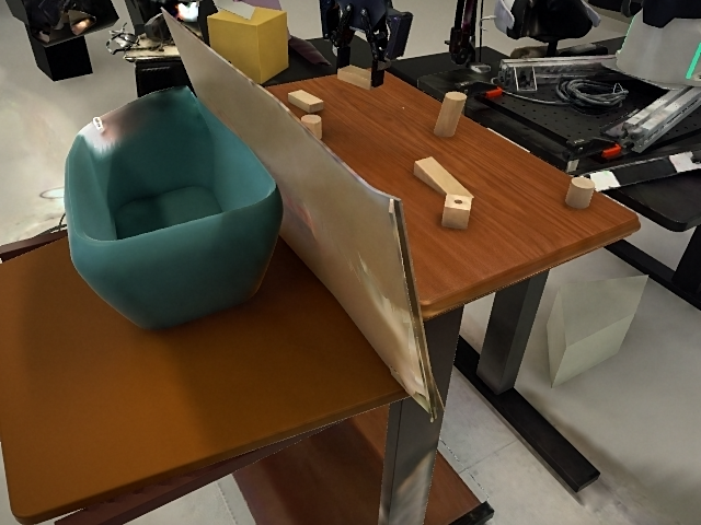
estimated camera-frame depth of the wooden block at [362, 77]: 812 millimetres.
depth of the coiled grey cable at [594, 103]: 999 millimetres.
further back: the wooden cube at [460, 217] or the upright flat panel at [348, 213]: The wooden cube.
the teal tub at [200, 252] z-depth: 636 millimetres.
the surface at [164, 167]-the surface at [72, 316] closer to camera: The surface at [72, 316].
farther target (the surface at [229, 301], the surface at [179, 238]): The surface at [229, 301].
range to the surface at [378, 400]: 658 millimetres.
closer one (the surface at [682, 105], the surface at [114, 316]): The surface at [114, 316].
